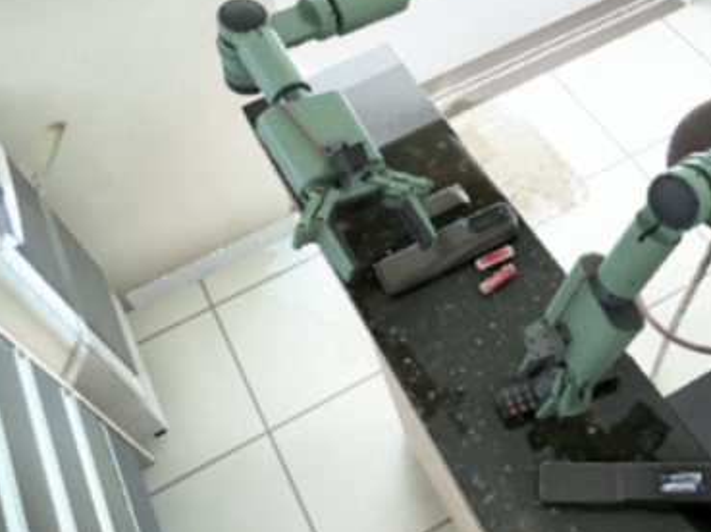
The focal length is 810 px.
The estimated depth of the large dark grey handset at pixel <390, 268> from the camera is 107.3 centimetres.
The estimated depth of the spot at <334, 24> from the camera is 95.0 centimetres.
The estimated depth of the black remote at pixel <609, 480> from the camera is 87.9 centimetres.
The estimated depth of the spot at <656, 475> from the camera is 86.6 centimetres.
